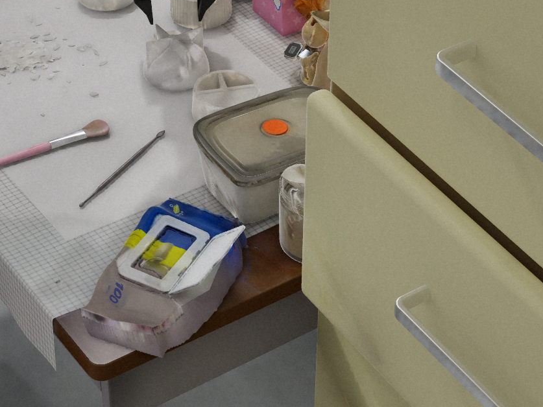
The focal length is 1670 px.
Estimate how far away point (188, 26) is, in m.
2.204
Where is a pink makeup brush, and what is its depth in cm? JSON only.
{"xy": [98, 129], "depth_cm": 201.3}
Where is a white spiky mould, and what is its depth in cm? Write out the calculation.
Pixel: (164, 54)
Edges: (145, 56), (208, 60)
Size in the image = sqrt((208 - 145)^2 + (60 - 56)^2) = 63 px
Physical size: about 8.0 cm
Depth = focal length * physical size / size in the image = 1670 * 8.0 / 63 = 212.1 cm
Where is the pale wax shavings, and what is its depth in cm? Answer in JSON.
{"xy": [37, 56], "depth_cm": 213.0}
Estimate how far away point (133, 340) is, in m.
1.747
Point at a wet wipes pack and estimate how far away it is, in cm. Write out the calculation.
Pixel: (137, 286)
Edges: (121, 248), (216, 310)
Size in the image = sqrt((216 - 121)^2 + (310 - 248)^2) = 113 px
Physical size: about 12.5 cm
Depth = focal length * physical size / size in the image = 1670 * 12.5 / 113 = 184.7 cm
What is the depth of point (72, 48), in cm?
215.4
